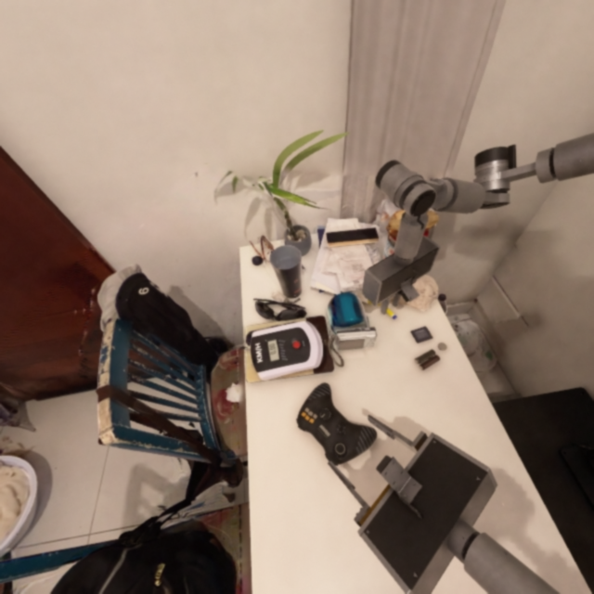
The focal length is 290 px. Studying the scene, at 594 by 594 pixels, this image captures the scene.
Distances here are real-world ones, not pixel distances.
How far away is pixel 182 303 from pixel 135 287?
467 mm

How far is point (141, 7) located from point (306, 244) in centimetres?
56.5

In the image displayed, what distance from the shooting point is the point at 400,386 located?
0.635 m

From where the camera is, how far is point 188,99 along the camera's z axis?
24.21 inches

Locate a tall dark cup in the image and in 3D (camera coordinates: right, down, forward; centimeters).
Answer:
(282, 263), at (-3.7, -8.8, 75.4)

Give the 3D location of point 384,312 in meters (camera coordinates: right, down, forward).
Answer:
(0.214, 0.037, 0.711)

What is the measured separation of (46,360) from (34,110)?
113.7cm

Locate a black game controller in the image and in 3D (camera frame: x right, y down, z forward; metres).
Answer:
[345,441], at (0.091, 0.270, 0.545)

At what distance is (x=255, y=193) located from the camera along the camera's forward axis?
2.683ft

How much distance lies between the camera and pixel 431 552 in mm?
309

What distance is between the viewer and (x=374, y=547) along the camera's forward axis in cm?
33.8

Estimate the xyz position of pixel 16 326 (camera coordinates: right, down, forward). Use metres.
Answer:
(-1.042, 0.108, 1.080)

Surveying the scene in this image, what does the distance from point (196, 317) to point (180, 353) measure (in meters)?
0.413

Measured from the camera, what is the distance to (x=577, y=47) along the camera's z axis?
2.153 ft

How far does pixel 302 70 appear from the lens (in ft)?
1.987

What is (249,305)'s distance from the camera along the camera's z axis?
79.6 centimetres

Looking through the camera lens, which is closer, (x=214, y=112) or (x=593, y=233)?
(x=214, y=112)

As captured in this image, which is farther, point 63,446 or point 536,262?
point 63,446

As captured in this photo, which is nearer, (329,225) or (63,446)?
(329,225)
